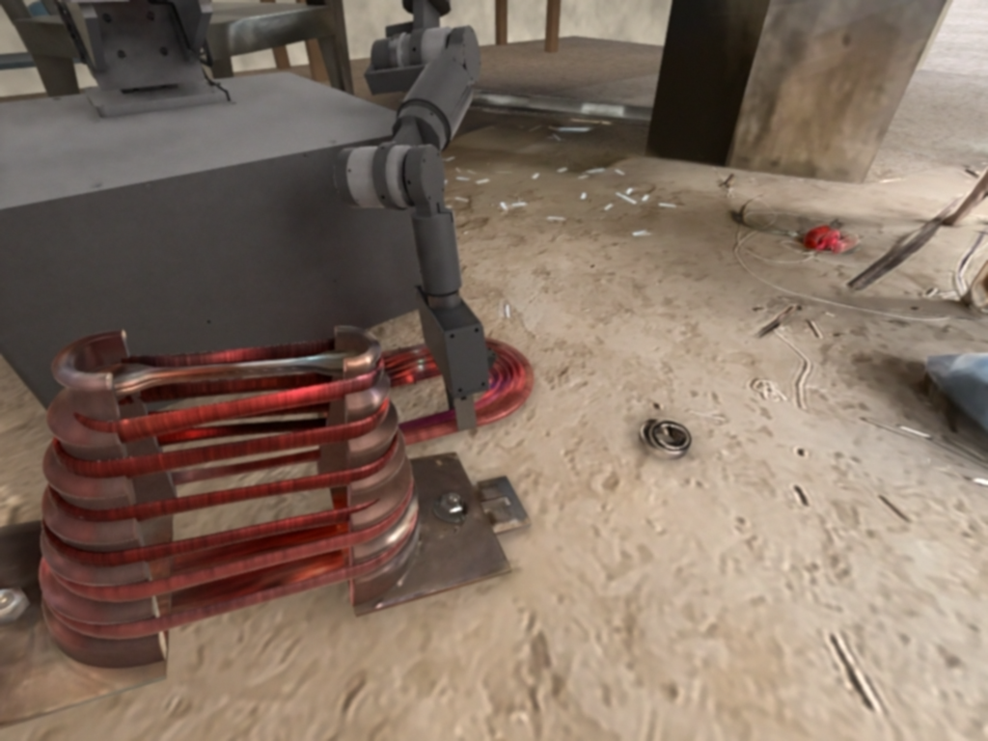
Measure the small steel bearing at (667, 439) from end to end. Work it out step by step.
Physical size ≈ 6.3 cm
Endpoints: (639, 432), (690, 445)
Size in the image = sqrt((690 - 639)^2 + (445 - 432)^2) = 53 px
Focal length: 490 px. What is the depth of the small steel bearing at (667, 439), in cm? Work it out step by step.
Depth = focal length * physical size / size in the image = 490 * 6.3 / 53 = 58.2 cm
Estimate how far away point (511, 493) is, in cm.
57.2
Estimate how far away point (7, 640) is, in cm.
35.2
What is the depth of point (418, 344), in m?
0.795
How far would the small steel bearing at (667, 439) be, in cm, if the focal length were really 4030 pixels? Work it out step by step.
Depth = focal length * physical size / size in the image = 4030 * 6.3 / 53 = 479.0 cm
